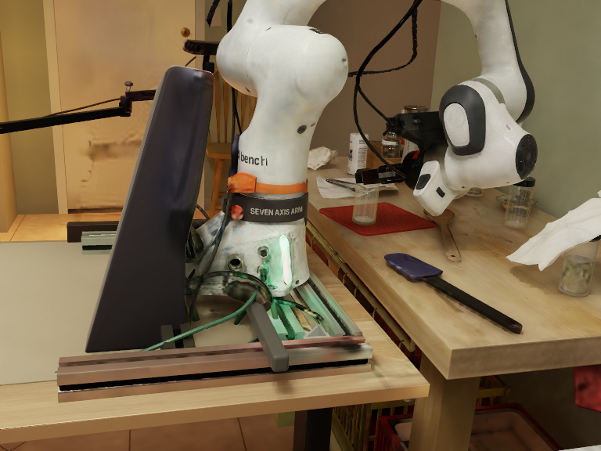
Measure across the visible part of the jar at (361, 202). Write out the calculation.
Real size: about 4.7 cm
Edges: (353, 202), (377, 204)
Size in the image = sqrt((377 - 353)^2 + (204 - 202)^2) = 24 px
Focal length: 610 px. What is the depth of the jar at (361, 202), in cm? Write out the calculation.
Distance from the camera = focal length * real size / size in the image = 610 * 4.7 / 24 = 119.5 cm
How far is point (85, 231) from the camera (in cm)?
119.4
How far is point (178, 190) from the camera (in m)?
0.77
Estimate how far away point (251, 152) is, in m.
0.90
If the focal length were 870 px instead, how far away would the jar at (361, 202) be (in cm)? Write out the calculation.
Distance from the camera = focal length * real size / size in the image = 870 * 4.7 / 24 = 170.4 cm
